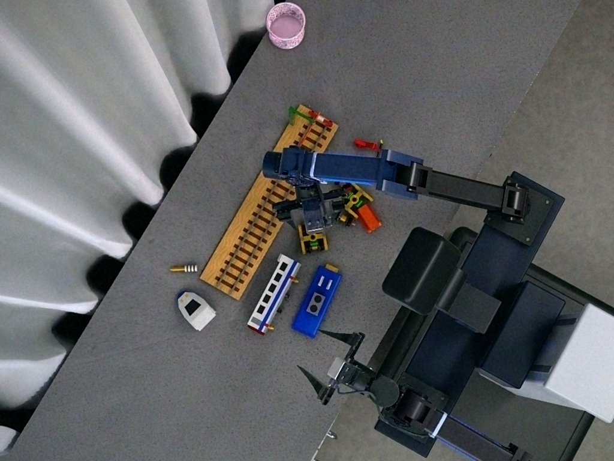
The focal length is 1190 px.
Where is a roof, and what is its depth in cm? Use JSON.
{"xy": [328, 287], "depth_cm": 278.5}
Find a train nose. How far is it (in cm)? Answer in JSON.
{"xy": [197, 317], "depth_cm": 276.9}
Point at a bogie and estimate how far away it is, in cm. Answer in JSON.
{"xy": [316, 236], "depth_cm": 280.9}
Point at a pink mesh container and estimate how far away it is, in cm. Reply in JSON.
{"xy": [291, 33], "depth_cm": 288.8}
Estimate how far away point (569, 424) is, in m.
3.332
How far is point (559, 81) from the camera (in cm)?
369.2
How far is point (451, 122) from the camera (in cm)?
286.9
